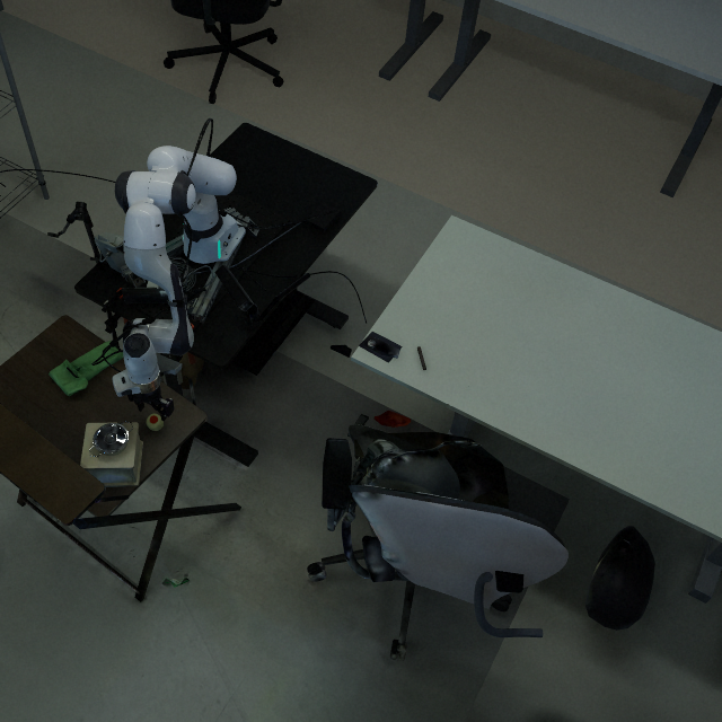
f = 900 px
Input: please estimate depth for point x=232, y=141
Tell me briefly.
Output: 3.44m.
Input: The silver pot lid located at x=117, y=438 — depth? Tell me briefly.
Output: 2.55m from the camera.
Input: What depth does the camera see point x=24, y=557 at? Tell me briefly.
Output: Around 3.22m.
